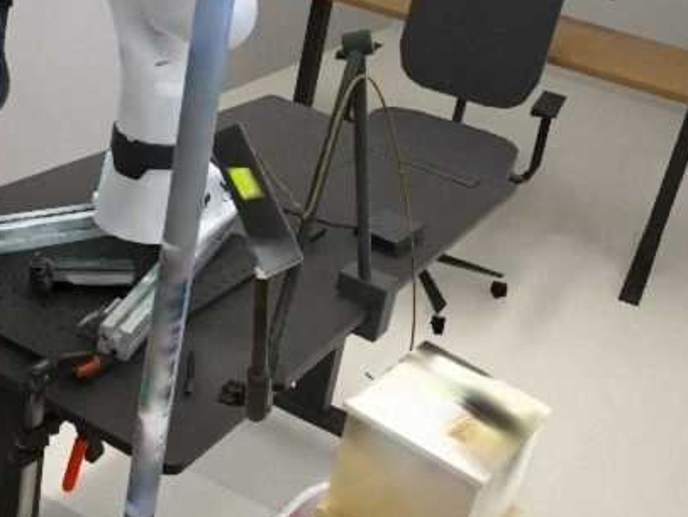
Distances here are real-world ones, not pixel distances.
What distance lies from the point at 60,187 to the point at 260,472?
93.5cm

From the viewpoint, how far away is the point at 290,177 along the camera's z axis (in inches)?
74.21

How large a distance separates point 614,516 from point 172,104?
63.50 inches

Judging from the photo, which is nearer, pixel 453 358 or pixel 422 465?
pixel 422 465

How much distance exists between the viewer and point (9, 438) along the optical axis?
4.367 ft

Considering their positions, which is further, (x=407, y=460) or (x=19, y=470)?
(x=19, y=470)

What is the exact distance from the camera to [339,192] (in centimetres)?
186.9

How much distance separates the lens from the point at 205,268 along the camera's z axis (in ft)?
4.830

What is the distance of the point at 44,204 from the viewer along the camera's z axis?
5.181ft

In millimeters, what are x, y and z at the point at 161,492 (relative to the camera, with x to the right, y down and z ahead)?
(-385, 492, 2194)

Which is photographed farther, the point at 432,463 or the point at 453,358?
the point at 453,358

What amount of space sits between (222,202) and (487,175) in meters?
0.757

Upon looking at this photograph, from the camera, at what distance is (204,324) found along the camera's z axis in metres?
1.366

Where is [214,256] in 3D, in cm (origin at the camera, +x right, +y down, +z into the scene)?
(-19.1, -0.3, 151.1)

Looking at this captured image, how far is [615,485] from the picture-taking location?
2.544 m

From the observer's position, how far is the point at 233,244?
1558mm

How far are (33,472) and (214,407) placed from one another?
21.8 centimetres
